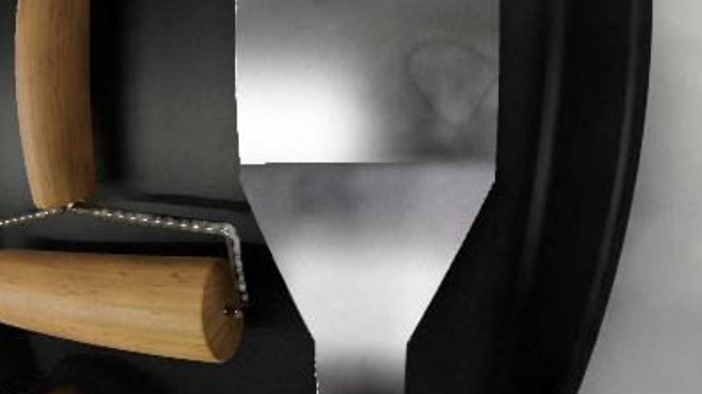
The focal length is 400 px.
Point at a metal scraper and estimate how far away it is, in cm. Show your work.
Position in the image: (343, 69)
Edge pixels: (255, 213), (477, 213)
Size in pixels = 477 - 255 = 222 px
Physical size ≈ 5.7 cm
Distance = focal length × physical size / size in pixels = 400 × 5.7 / 222 = 10.3 cm
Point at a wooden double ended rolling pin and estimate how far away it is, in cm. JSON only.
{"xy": [197, 318], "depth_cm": 8.7}
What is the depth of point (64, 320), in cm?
8.7
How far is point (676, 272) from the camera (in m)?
0.12
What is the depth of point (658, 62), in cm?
9.8
